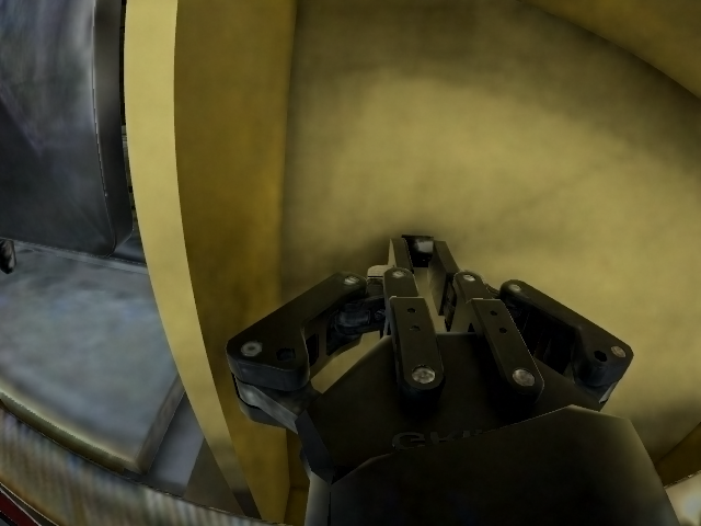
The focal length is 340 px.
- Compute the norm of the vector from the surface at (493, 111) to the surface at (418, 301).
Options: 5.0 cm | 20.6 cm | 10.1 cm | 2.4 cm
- 10.1 cm
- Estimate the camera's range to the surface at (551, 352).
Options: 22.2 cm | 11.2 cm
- 11.2 cm
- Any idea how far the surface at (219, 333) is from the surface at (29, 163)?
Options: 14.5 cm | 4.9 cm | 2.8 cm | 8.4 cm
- 14.5 cm
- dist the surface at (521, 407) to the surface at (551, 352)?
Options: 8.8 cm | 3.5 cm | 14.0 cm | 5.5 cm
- 5.5 cm
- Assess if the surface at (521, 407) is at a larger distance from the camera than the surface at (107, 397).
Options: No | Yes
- No
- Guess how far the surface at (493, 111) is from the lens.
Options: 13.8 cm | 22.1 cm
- 13.8 cm
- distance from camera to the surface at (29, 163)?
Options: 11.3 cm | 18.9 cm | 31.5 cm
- 11.3 cm
